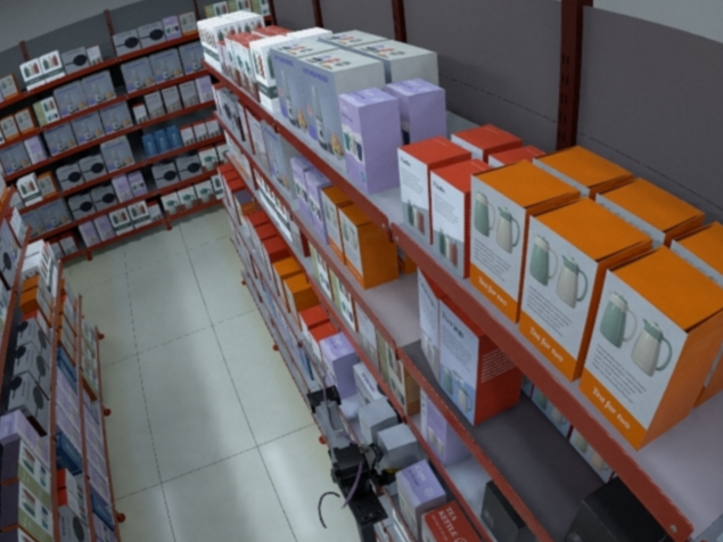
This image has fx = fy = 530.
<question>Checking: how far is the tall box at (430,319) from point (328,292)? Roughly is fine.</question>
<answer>~0.9 m</answer>
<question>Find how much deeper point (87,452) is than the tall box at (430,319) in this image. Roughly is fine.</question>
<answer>~1.2 m</answer>
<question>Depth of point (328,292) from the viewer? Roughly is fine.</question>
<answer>~2.1 m</answer>
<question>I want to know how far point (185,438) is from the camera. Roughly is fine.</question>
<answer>~2.9 m</answer>
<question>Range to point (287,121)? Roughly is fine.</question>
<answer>~1.8 m</answer>
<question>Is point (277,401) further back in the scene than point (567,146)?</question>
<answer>yes</answer>
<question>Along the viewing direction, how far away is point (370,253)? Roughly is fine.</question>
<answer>~1.5 m</answer>
